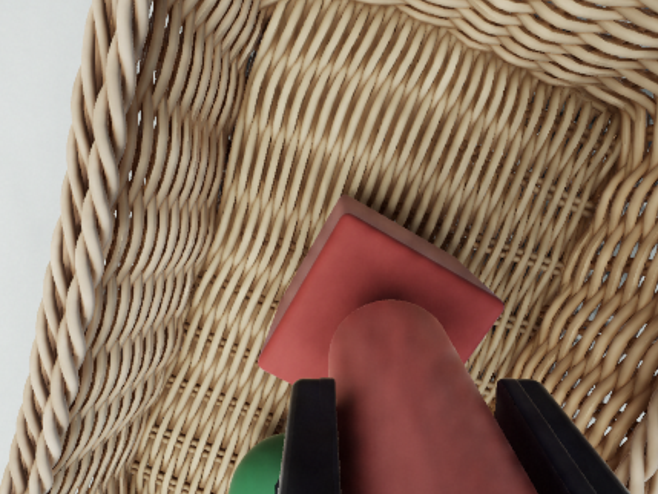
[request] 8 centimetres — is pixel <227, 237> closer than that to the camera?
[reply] No.
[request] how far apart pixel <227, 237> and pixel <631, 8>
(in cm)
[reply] 14.2
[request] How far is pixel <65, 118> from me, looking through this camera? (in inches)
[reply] 6.6
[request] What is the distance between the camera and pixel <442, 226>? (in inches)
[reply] 6.2
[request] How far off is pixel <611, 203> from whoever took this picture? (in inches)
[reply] 6.2
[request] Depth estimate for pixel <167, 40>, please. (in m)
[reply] 0.118
